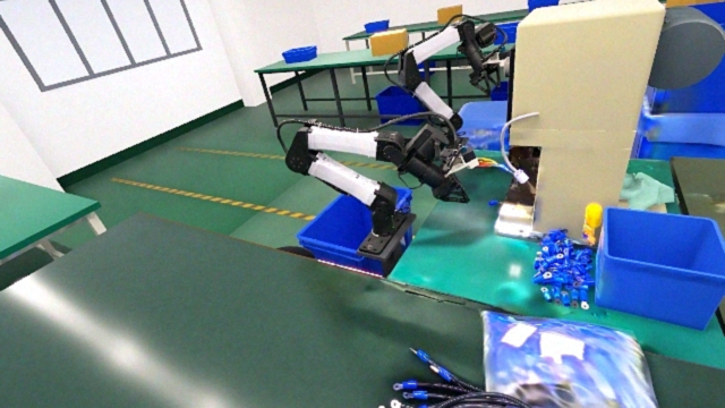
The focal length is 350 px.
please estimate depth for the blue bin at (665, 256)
76 cm
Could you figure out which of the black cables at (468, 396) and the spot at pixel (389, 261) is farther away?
the spot at pixel (389, 261)
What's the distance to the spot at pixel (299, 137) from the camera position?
87 cm
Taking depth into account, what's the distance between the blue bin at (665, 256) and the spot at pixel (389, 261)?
66 cm
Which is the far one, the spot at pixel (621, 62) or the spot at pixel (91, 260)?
the spot at pixel (91, 260)
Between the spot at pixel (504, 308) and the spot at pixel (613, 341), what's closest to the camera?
the spot at pixel (613, 341)
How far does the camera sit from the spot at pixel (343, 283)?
89 cm
